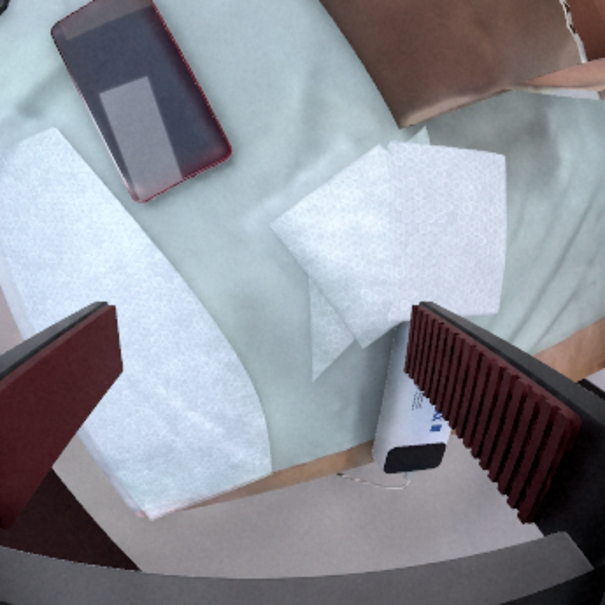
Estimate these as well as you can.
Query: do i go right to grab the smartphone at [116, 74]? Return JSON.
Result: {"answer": false}
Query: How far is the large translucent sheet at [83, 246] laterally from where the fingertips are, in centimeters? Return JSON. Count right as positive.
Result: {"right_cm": -13.1}
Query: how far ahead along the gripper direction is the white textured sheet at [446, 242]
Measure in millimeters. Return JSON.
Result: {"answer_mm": 139}
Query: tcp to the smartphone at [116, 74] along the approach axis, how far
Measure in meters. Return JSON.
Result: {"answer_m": 0.144}
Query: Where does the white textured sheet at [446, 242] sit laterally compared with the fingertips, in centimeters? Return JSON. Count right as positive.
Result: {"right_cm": 13.3}
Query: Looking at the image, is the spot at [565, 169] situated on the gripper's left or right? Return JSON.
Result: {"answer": "right"}
